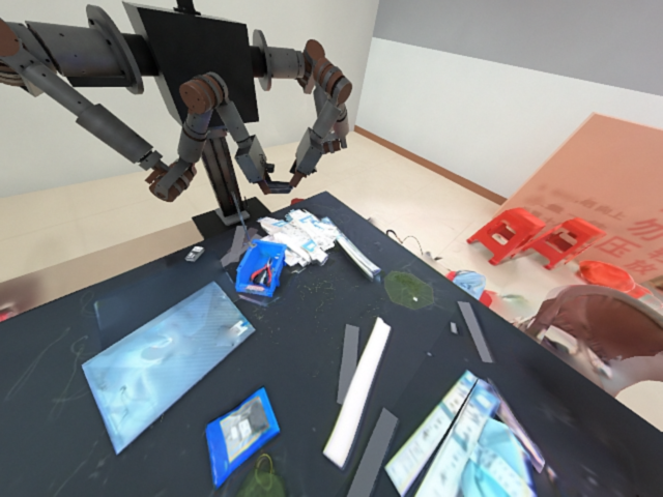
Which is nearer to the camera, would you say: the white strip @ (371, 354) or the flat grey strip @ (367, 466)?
the flat grey strip
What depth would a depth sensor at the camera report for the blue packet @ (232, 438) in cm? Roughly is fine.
42 cm
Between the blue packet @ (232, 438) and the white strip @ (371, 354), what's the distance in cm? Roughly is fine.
38 cm
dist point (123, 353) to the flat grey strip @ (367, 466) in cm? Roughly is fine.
65 cm
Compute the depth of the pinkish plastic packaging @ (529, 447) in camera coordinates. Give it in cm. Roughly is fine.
47 cm
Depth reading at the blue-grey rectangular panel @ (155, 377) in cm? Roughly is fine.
47 cm
